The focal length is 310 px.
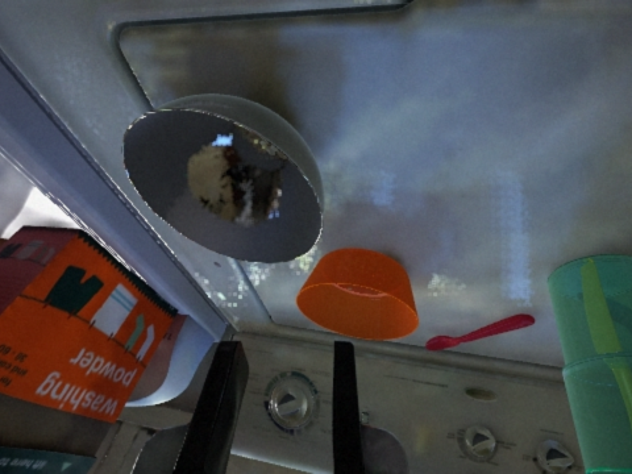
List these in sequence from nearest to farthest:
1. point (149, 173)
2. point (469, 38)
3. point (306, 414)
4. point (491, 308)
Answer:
point (469, 38) < point (149, 173) < point (491, 308) < point (306, 414)

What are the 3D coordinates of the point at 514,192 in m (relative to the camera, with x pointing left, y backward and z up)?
(-0.136, -0.202, 0.030)

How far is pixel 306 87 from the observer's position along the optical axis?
184 mm

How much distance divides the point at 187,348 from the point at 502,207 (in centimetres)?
58.6

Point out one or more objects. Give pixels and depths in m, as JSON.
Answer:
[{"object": "red spoon", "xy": [516, 319], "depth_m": 0.312}, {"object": "silver metal bowl", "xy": [175, 152], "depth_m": 0.212}, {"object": "cycle dial", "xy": [302, 399], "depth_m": 0.470}, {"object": "control knob", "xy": [556, 458], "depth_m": 0.393}, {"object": "orange bowl", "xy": [383, 279], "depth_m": 0.256}]

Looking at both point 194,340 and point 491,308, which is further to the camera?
point 194,340

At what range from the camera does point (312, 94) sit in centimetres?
18.6

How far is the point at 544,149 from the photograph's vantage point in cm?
17.5

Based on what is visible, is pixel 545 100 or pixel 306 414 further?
pixel 306 414

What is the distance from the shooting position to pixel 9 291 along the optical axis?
13.79 inches

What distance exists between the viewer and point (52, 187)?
0.33 meters

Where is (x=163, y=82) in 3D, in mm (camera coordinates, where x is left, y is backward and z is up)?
(99, -206, 102)

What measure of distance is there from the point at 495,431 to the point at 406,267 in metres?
0.33

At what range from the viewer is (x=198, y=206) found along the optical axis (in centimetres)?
23.6

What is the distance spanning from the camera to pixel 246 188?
247mm

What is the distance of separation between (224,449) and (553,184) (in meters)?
0.23

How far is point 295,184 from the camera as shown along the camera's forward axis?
23.1 cm

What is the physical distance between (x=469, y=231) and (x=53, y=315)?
46.1 centimetres
